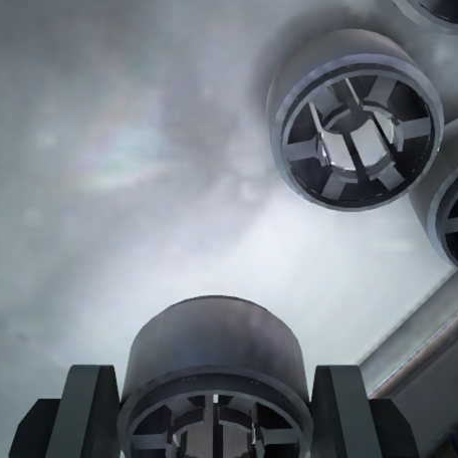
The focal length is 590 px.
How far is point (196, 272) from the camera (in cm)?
16.9
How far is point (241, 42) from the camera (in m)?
0.133
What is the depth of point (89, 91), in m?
0.140
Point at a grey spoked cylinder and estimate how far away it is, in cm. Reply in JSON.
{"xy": [330, 60], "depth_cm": 11.5}
